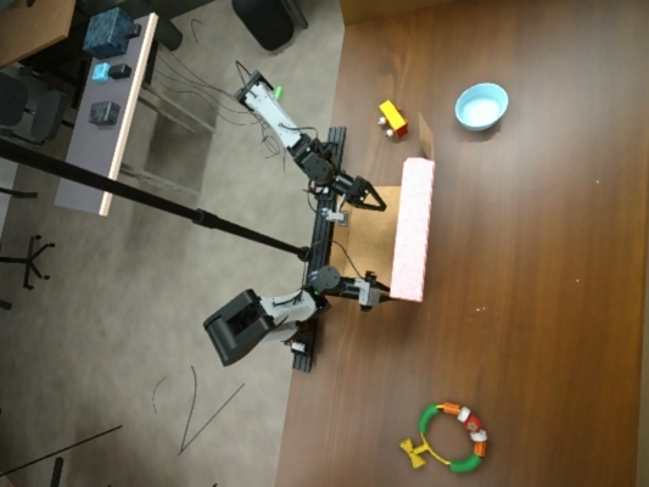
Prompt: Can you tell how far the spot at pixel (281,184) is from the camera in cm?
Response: 199.4

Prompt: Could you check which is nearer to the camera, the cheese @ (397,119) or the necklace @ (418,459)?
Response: necklace

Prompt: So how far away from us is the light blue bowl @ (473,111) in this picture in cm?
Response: 82.3

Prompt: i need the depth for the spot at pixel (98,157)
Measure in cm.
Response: 164.1

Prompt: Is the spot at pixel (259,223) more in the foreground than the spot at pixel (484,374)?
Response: Nope

